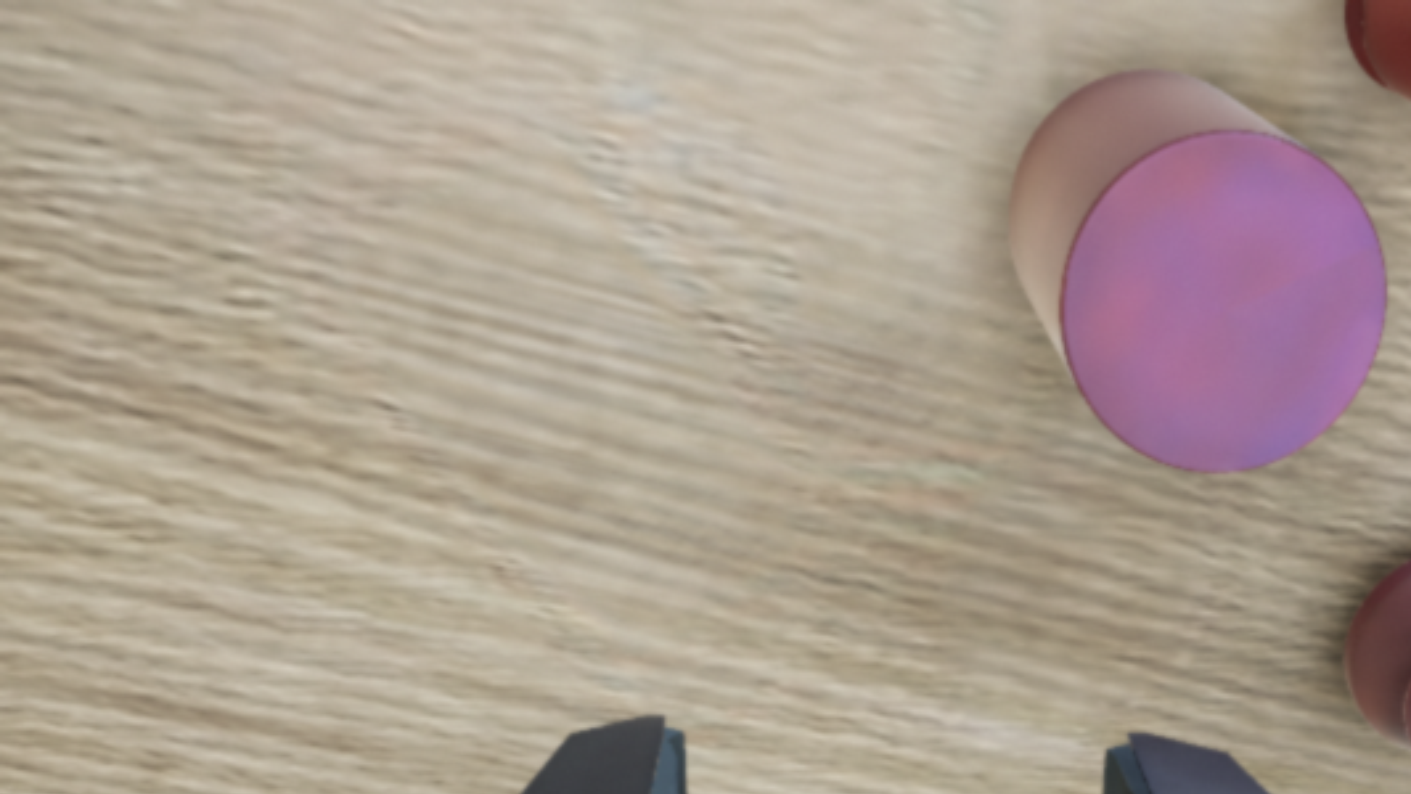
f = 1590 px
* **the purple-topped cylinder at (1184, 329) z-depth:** 18.1 centimetres
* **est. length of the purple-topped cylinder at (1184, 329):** 5.3 centimetres
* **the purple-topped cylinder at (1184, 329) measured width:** 3.6 centimetres
